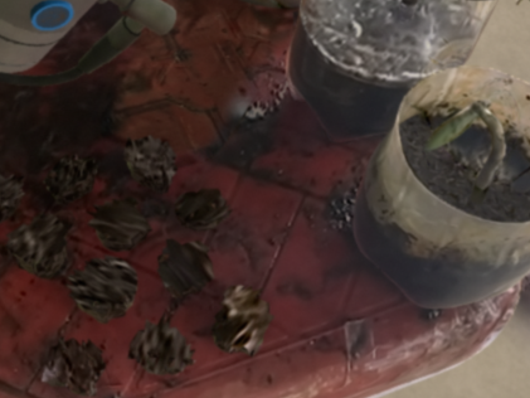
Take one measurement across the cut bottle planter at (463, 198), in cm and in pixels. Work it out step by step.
Physical span ≈ 13.0 cm
Opposite edges: (408, 298), (529, 83)
Apparent span = √((529 − 408)² + (298 − 83)²) = 247 px
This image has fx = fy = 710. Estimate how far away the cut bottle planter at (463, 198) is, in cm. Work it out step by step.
Distance = focal length × physical span ÷ apparent span = 710 × 13.0 ÷ 247 = 37.4 cm
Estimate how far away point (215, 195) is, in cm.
43.0
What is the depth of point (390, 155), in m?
0.358
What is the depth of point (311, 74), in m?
0.434
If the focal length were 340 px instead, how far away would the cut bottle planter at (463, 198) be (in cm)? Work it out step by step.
Distance = focal length × physical span ÷ apparent span = 340 × 13.0 ÷ 247 = 17.9 cm
